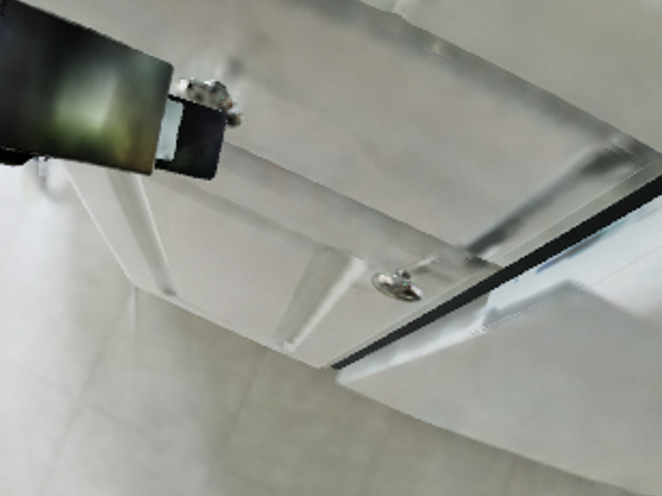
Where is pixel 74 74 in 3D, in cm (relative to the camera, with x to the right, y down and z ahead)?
(-5.1, -3.3, 11.7)

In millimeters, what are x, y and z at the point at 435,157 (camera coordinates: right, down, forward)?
(38, -33, 229)

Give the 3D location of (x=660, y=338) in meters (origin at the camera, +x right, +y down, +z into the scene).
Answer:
(0.156, 0.045, 0.277)

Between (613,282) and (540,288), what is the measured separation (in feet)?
0.20

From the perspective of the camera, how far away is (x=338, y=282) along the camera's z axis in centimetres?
45.3

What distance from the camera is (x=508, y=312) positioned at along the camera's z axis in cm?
33.8

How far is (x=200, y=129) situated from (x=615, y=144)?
0.415ft

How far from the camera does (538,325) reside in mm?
326

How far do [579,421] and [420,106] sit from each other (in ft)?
1.36

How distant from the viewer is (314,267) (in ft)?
1.42

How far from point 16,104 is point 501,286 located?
12.01 inches

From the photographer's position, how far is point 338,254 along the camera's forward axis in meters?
0.40

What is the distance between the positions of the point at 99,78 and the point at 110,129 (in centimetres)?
1.2

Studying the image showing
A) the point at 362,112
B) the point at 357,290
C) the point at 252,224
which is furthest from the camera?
the point at 357,290

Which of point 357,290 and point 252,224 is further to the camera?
point 357,290

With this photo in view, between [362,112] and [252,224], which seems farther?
[252,224]

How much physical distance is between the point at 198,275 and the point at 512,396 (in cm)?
31.1

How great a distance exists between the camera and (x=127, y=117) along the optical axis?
0.438 ft

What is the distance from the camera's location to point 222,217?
0.41 meters

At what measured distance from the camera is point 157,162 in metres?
0.18

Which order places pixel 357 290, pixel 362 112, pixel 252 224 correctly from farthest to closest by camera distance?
pixel 357 290, pixel 252 224, pixel 362 112

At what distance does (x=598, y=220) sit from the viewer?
253 millimetres
